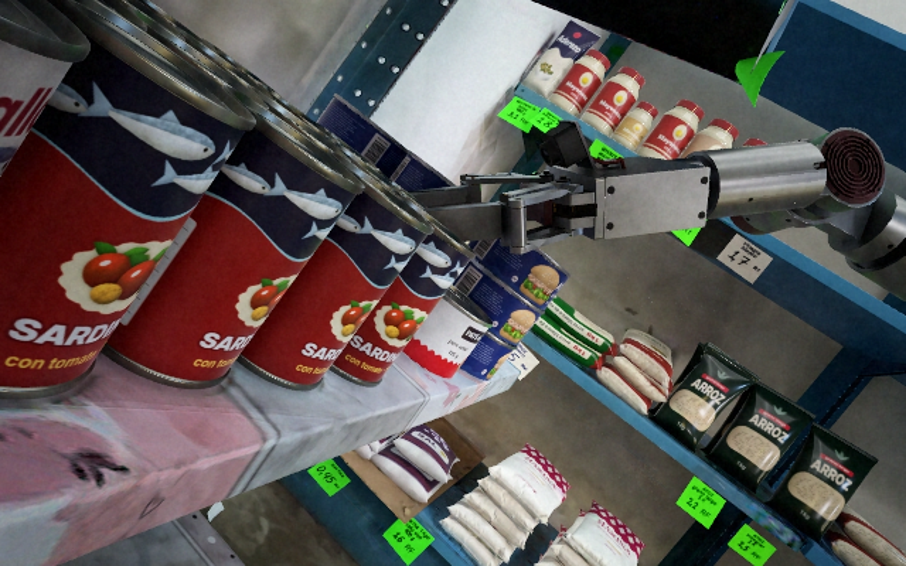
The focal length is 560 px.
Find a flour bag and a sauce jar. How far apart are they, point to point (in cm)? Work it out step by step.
Flour bag: at (530, 464), depth ≈ 114.3 cm
Sauce jar: at (595, 116), depth ≈ 115.2 cm
Gap across the image ≈ 73.2 cm
Depth gap = 115.2 - 114.3 = 0.9 cm
Straight-line distance = sqrt(gap across the image^2 + depth gap^2) = sqrt(73.2^2 + 0.9^2) = 73.2 cm
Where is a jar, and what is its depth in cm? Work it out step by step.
Pixel: (572, 96)
Opposite edges: (567, 71), (595, 91)
Size in pixels = sqrt((595 - 567)^2 + (91 - 71)^2) = 34 px
True size ≈ 7.4 cm
Depth = focal length * true size / size in pixels = 560 * 7.4 / 34 = 121.9 cm
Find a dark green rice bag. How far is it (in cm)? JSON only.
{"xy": [830, 487], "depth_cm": 99.0}
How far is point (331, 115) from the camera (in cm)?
48.0
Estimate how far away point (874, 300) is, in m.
0.970
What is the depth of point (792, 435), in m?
1.047
